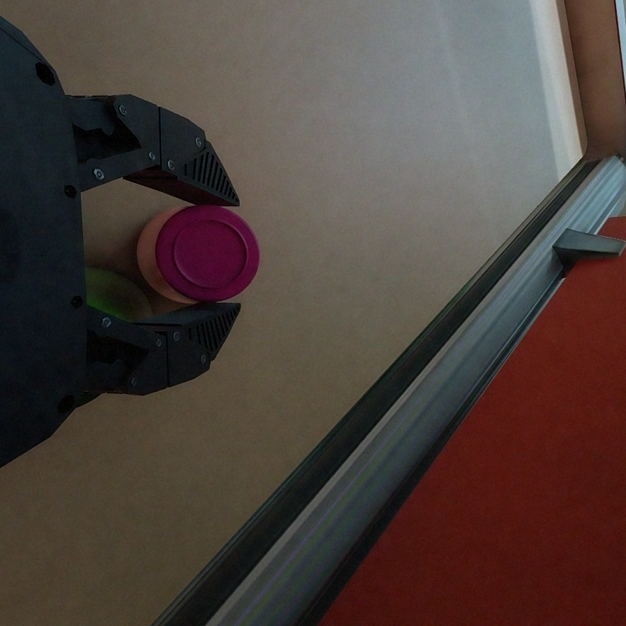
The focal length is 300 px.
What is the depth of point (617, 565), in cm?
19.0
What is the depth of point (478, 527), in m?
0.239
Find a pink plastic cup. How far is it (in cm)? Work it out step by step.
Pixel: (196, 263)
Edge pixels: (194, 205), (201, 302)
Apparent size = √((201 - 194)² + (302 - 205)²) = 97 px
Real size ≈ 5.3 cm
Depth = focal length × real size / apparent size = 300 × 5.3 / 97 = 16.4 cm
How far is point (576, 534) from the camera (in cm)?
21.0
